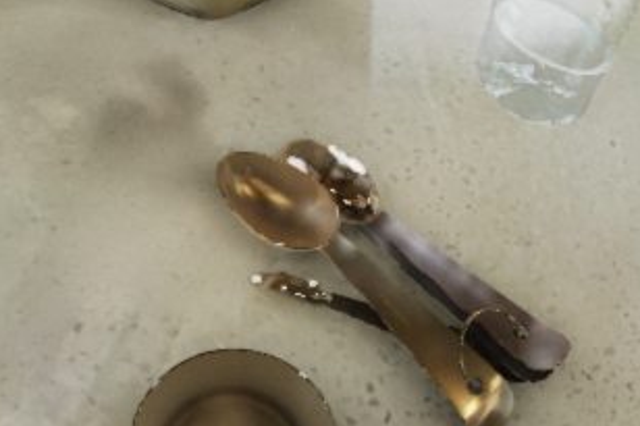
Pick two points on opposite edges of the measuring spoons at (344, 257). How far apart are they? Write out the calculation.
Actual span ≈ 13.7 cm
Edge pixels: (224, 155), (513, 399)
Apparent span = √((513 - 224)² + (399 - 155)²) = 378 px
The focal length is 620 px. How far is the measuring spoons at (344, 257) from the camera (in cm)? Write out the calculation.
Distance = focal length × actual span / apparent span = 620 × 13.7 / 378 = 22.5 cm
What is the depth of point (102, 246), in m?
0.228
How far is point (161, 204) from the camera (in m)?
0.240
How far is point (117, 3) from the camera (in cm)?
31.7
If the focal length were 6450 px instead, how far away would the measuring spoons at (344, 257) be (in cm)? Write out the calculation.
Distance = focal length × actual span / apparent span = 6450 × 13.7 / 378 = 233.8 cm
